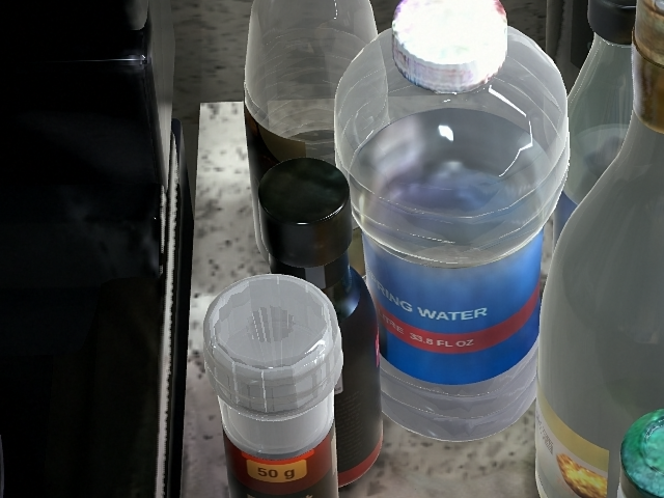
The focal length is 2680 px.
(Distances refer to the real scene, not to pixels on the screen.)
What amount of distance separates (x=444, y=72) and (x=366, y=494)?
21.3 cm

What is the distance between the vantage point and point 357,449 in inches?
41.74

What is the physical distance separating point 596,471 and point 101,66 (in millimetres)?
245

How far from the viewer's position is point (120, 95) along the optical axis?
3.430 ft

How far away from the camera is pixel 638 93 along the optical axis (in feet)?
2.912

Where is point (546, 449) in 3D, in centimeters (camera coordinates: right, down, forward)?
(8.2, 7.7, 102.9)

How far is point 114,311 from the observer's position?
106.2 cm

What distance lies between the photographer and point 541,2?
116.5cm

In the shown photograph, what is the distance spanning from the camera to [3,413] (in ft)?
3.437

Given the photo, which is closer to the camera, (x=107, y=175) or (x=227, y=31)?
(x=107, y=175)

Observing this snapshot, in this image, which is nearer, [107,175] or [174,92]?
[107,175]

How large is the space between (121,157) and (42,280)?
59 mm

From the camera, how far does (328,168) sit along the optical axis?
97.5 centimetres

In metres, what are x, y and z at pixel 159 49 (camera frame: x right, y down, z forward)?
(-0.069, -0.080, 1.071)

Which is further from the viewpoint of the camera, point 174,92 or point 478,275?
point 174,92

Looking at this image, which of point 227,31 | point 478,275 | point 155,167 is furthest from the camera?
point 227,31

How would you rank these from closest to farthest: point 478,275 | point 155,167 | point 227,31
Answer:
point 478,275 → point 155,167 → point 227,31

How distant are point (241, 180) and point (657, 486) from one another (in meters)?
0.314

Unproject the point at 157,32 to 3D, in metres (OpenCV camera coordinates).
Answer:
(-0.069, -0.086, 1.064)

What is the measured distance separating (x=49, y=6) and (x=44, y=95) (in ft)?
0.212

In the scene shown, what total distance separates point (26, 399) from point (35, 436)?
0.060 ft

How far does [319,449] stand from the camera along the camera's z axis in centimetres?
99.1

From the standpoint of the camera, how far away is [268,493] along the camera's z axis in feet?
3.286
